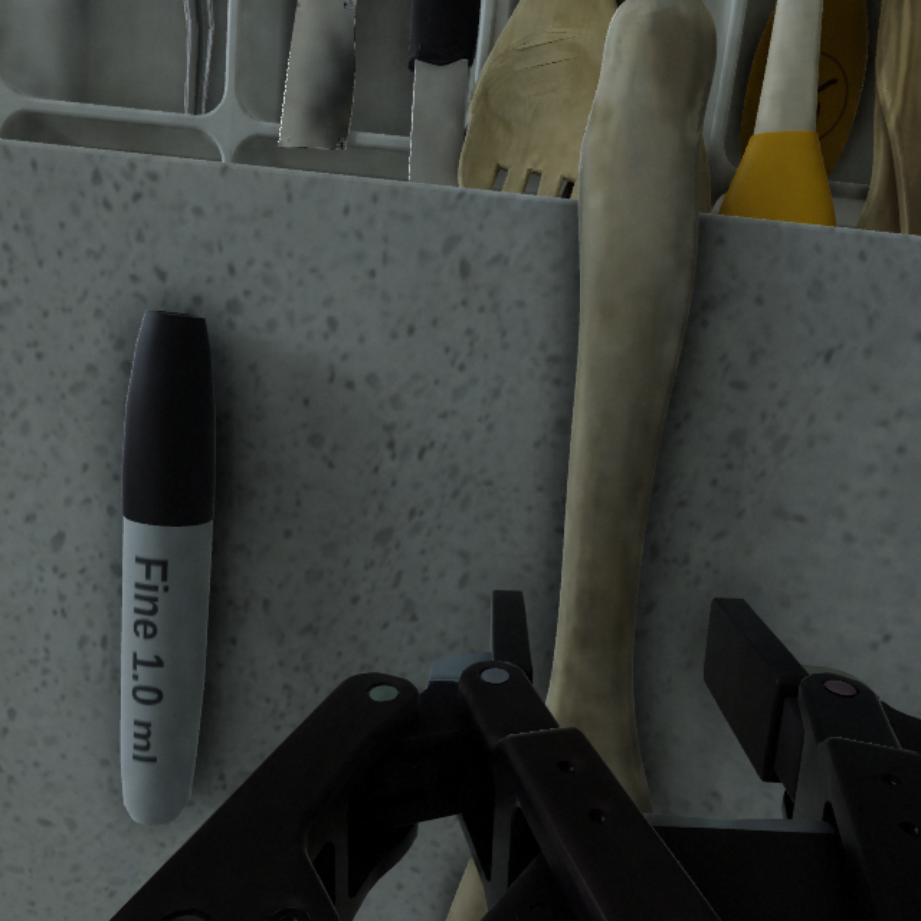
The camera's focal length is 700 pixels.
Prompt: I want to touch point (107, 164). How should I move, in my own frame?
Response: To get to point (107, 164): 12.4 cm to the left, 10.9 cm up and 3.0 cm forward.

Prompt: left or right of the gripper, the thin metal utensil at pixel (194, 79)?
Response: Left, as far as I can tell.

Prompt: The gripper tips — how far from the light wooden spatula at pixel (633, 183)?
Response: Something like 10.5 cm.

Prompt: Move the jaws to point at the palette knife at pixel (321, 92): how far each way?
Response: 9.3 cm to the left and 15.5 cm up, then it's aligned.

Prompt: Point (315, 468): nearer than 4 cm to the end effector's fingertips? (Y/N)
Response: N.

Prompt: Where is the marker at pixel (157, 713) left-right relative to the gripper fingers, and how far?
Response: 11.5 cm to the left, roughly.

